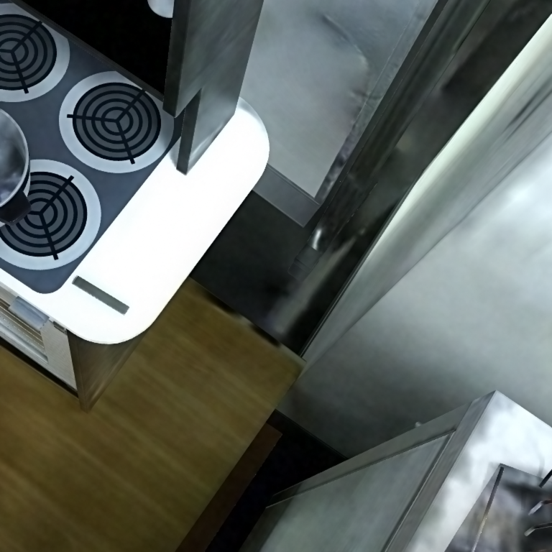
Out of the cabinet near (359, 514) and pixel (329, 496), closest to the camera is the cabinet near (359, 514).
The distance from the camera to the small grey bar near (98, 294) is 35.3 inches.
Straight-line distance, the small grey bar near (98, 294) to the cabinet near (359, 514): 13.0 inches.
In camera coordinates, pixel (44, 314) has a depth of 36.8 inches.
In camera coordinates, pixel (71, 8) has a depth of 29.9 inches.
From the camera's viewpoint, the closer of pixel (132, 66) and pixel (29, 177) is pixel (132, 66).
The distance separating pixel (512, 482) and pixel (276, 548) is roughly 24.7 inches.
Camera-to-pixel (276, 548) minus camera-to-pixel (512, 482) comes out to 22.1 inches.
